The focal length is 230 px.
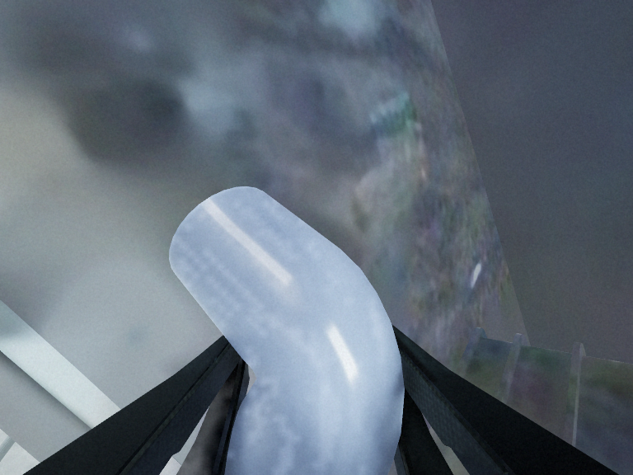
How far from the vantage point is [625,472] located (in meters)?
0.135

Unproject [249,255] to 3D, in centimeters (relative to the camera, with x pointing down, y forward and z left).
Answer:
(0.5, 6.3, 1.9)

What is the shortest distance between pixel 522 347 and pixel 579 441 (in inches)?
3.22

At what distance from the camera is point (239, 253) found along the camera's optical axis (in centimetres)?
6.4

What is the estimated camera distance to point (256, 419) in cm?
6.3

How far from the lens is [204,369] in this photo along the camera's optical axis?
0.202 feet

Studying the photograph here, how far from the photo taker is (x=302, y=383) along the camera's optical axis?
53 mm

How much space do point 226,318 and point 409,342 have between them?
58 mm

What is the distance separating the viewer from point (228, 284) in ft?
0.205

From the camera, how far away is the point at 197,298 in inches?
2.86

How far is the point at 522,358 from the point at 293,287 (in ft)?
0.906

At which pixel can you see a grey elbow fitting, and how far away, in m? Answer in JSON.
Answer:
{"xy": [229, 261], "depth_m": 0.064}

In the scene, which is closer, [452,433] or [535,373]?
[452,433]

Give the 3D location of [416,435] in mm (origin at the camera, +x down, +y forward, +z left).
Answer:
(61, 71, -31)

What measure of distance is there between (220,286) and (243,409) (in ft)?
0.136

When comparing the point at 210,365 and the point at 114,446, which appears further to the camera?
the point at 210,365

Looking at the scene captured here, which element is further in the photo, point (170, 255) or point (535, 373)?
point (535, 373)

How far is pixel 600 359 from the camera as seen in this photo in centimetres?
18.9
